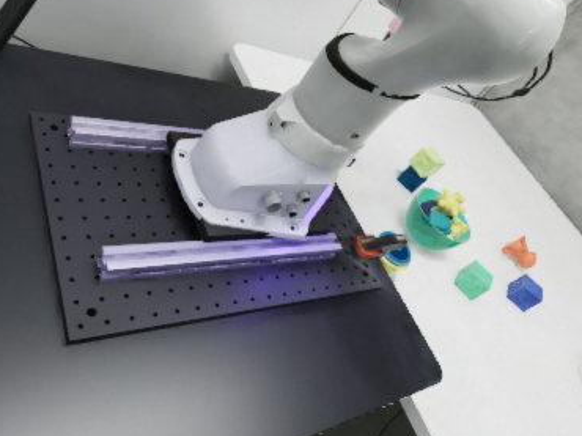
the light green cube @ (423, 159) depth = 45 in
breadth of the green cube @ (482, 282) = 3 in
